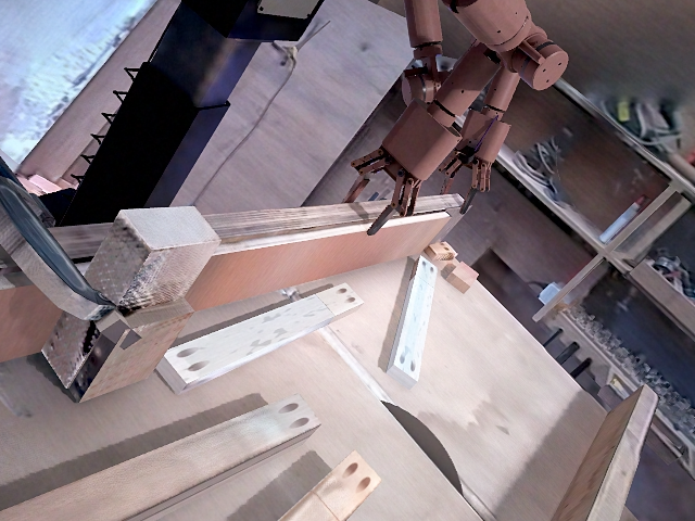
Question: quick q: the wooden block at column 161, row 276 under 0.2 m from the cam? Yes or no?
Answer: no

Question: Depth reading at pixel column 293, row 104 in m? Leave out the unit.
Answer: 2.25

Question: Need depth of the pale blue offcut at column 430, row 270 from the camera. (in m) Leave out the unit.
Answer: 1.21

